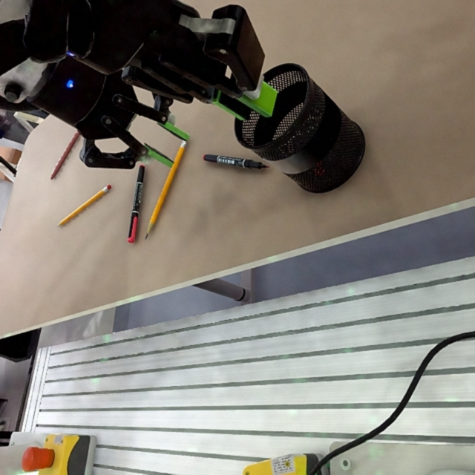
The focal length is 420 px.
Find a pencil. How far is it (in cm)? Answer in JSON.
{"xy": [179, 156], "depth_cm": 61.7}
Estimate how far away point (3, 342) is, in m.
1.892
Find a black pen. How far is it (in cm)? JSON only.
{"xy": [141, 167], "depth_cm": 67.7}
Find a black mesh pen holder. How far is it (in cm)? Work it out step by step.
Location: (338, 133)
Opposite edges: (276, 168), (328, 95)
Size in the image = √((328 - 276)² + (168 - 95)²) = 90 px
Actual size ≈ 7.6 cm
Depth = focal length × actual size / size in the image = 420 × 7.6 / 90 = 35.5 cm
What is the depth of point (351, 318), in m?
0.501
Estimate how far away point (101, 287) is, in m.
0.657
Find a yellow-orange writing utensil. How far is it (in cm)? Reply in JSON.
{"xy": [88, 202], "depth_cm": 77.7}
